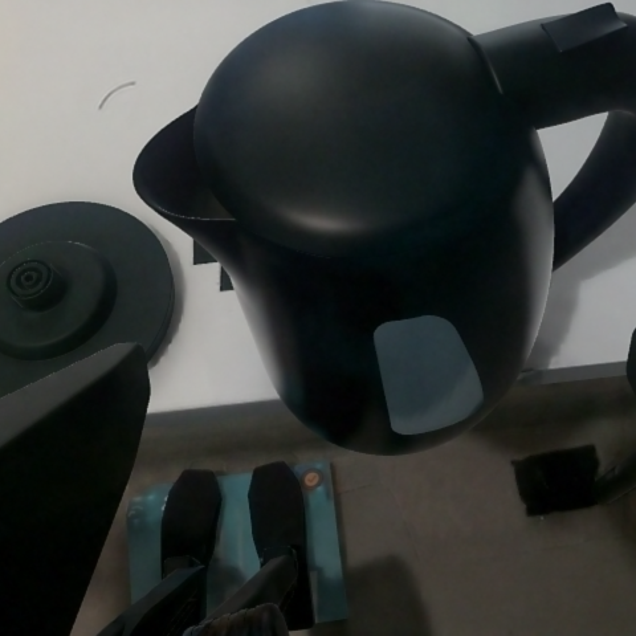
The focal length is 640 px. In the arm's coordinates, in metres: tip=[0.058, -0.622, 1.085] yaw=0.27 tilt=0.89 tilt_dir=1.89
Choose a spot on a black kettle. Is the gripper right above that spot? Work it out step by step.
Black kettle: at (379, 334)
Where the gripper would land: (387, 602)
Gap right in the picture: about 0.000 m
Gap up in the picture: about 0.052 m
Picture right, in the arm's axes = (cos(yaw), sin(yaw)) = (cos(0.27), sin(0.27)) = (0.964, 0.267)
Picture up, in the arm's axes = (-sin(yaw), cos(yaw)) = (-0.267, 0.964)
Move = gap right * picture right + gap up * picture up = 0.000 * (0.964, 0.267) + 0.052 * (-0.267, 0.964) = (-0.014, 0.050) m
New position = tip + move = (0.058, -0.622) + (-0.014, 0.050) = (0.044, -0.572) m
Length of the move = sqrt((-0.014)^2 + 0.050^2) = 0.052 m
Lined up (within 0.02 m)? 0.052 >= 0.02, so no
